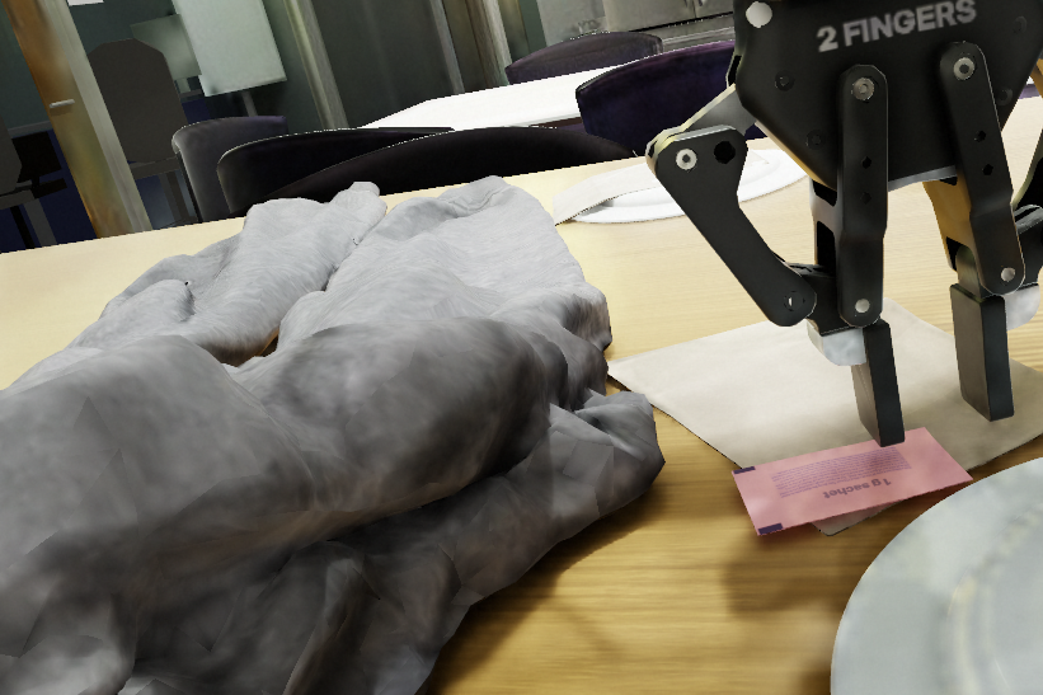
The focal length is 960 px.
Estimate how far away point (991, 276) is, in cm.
25.9
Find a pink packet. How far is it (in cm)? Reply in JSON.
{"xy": [800, 480], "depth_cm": 28.1}
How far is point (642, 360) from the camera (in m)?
0.398
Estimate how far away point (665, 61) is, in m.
1.491
